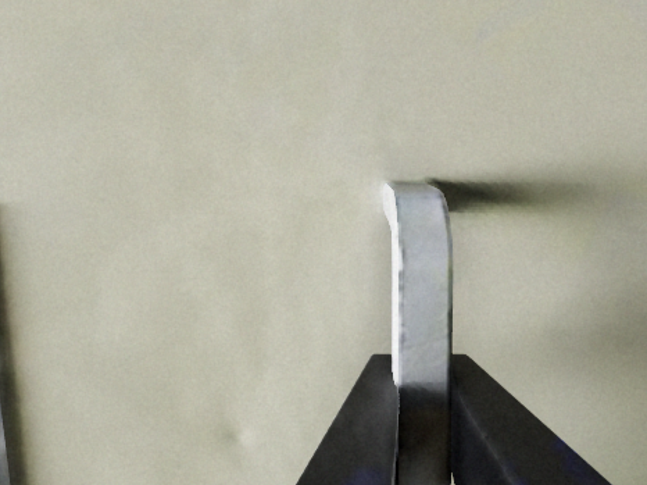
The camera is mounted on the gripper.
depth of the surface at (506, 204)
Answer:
The surface at (506, 204) sits about 9.7 centimetres away.
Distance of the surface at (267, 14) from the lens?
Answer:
I'd estimate 9.4 centimetres.
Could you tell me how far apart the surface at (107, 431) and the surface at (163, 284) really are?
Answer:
~3.7 centimetres
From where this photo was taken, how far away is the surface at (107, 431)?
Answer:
It's 11.1 centimetres away.
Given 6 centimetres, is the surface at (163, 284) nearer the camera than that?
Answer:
No
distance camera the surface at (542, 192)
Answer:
Estimated at 9.6 centimetres.
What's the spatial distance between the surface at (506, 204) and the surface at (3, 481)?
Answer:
approx 12.9 centimetres
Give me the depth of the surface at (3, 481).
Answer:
Around 11.2 centimetres.
